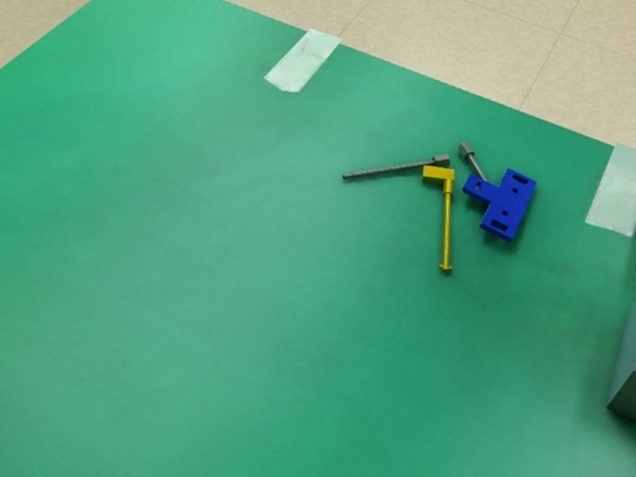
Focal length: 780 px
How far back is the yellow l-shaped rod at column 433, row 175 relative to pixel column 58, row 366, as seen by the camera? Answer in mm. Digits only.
170
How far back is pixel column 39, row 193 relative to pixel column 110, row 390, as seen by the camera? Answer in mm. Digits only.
134
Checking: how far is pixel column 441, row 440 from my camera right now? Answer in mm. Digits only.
633
